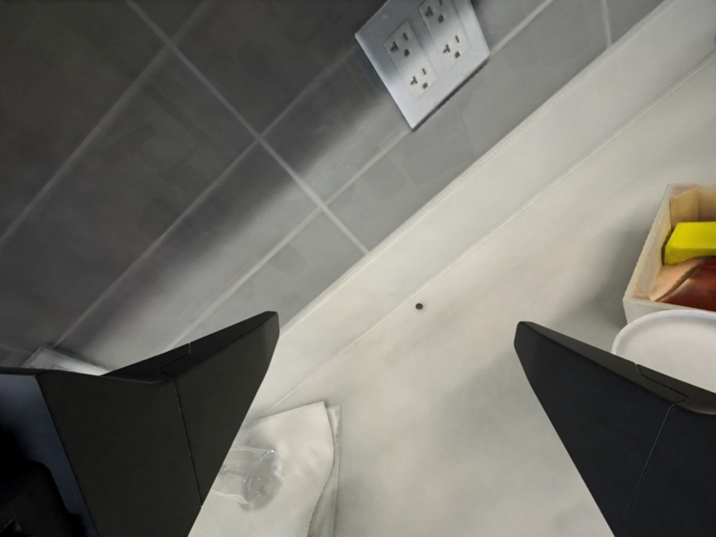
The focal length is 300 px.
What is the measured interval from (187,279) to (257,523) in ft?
1.126

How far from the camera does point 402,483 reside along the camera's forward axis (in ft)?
1.078

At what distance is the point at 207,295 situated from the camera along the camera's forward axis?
16.05 inches

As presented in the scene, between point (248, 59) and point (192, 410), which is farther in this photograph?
point (248, 59)

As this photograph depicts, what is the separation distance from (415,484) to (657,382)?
0.328 meters

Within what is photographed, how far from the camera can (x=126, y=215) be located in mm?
331

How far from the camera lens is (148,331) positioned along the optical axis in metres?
0.413

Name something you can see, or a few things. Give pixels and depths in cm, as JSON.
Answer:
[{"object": "yellow block", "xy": [695, 242], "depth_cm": 26.6}]

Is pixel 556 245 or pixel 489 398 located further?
pixel 556 245

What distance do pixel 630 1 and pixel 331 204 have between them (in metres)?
0.428

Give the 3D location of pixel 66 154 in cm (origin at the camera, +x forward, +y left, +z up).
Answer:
(29.0, 28.2, 11.1)

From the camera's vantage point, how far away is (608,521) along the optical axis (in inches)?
2.72

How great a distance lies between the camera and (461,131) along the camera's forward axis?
383 mm

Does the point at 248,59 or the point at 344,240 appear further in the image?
the point at 344,240

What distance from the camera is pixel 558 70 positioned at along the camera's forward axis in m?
0.376

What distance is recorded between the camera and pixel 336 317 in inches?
18.72

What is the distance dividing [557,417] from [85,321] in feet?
1.643

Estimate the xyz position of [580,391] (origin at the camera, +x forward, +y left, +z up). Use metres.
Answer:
(0.077, -0.057, -0.031)
